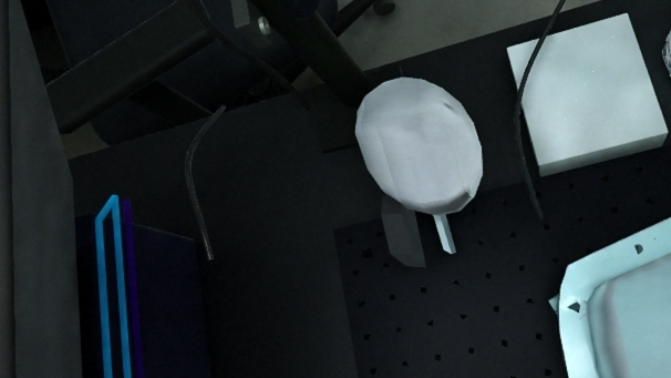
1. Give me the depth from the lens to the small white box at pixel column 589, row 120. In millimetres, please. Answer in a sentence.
From the lens, the small white box at pixel column 589, row 120 is about 455 millimetres away.
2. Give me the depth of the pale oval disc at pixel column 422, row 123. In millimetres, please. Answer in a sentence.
From the lens, the pale oval disc at pixel column 422, row 123 is about 386 millimetres away.
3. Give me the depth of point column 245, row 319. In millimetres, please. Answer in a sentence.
From the lens, point column 245, row 319 is about 552 millimetres away.
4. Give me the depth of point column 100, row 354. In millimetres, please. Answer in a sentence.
From the lens, point column 100, row 354 is about 435 millimetres away.
